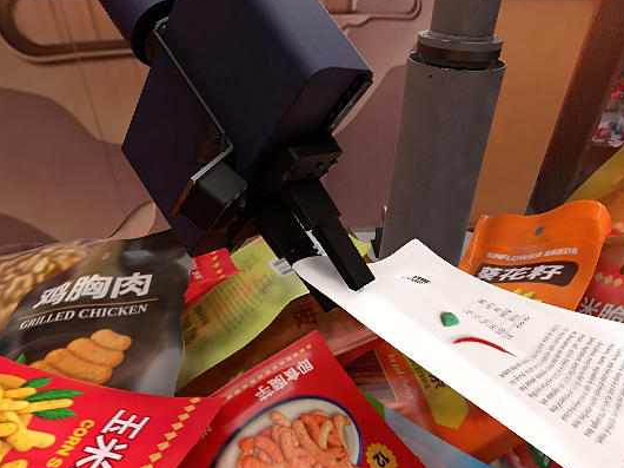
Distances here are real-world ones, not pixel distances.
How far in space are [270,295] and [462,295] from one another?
16.6 cm

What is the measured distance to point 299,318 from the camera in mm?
366

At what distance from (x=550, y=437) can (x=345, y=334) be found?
20.9cm

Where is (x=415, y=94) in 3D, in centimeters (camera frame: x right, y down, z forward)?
(17.1, -22.5, 72.2)

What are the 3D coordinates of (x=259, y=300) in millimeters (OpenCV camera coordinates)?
(-43, 56, 357)

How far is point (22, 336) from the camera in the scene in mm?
314

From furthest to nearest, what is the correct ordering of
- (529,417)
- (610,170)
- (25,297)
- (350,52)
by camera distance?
(610,170), (25,297), (350,52), (529,417)

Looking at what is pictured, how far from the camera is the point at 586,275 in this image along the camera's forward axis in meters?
0.321

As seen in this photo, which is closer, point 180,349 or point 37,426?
point 37,426

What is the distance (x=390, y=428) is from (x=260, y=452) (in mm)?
93

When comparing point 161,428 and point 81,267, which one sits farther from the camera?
point 81,267

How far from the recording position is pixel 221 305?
0.378 metres

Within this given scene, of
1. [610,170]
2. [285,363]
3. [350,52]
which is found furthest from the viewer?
[610,170]

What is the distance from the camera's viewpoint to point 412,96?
0.727 m

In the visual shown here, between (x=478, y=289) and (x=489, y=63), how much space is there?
0.551 m

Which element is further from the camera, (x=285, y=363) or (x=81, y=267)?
(x=81, y=267)

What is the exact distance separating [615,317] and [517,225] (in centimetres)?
11.4

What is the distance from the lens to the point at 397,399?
347mm

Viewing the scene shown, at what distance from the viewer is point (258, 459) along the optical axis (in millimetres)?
242

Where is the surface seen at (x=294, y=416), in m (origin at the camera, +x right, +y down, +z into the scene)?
(-0.010, 0.116, 0.263)

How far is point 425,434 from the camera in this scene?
30.3 centimetres

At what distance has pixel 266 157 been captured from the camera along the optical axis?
213 millimetres

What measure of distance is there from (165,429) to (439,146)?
630mm
